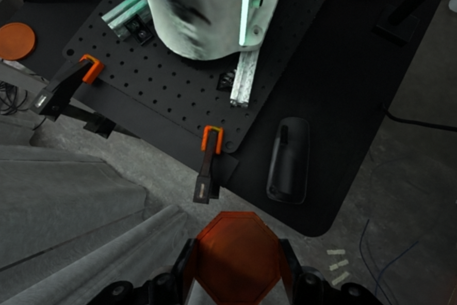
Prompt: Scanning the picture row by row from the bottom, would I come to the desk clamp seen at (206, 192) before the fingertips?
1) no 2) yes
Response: 1

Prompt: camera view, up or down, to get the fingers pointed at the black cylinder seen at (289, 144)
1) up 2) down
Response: 1

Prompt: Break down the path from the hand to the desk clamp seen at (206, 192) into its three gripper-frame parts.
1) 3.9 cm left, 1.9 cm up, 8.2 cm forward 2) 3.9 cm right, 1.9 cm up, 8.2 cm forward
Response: 1

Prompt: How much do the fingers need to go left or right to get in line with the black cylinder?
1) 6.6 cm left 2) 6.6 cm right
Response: 2

